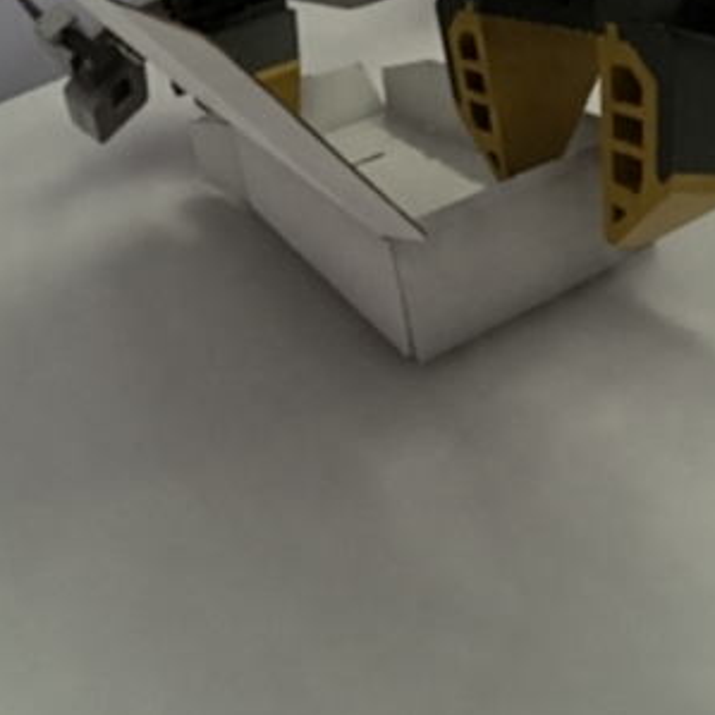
<question>what is distance of the white cardboard box located at (441, 266) to the camera</question>
<answer>I'd say 21.3 centimeters.</answer>
<question>Need to know the nearer one: the spot at pixel (350, 135) or the spot at pixel (584, 613).</question>
<answer>Closer: the spot at pixel (584, 613)</answer>
<question>From the viewpoint of this shot, is the spot at pixel (546, 58) under 33 centimeters away? True or false?</question>
<answer>true</answer>
<question>how far away is the spot at pixel (218, 202) from the camera in this shot</question>
<answer>Roughly 35.7 centimeters from the viewpoint.</answer>
<question>Can you tell how far the spot at pixel (589, 211) is from the camera?</question>
<answer>Estimated at 22.9 centimeters.</answer>
<question>Compute the depth of the spot at pixel (314, 489) in camera coordinates.</question>
<answer>Looks like 19.8 centimeters.</answer>
<question>If I'm looking through this camera, how far away is the spot at pixel (335, 137)?</question>
<answer>About 38.3 centimeters from the camera.</answer>
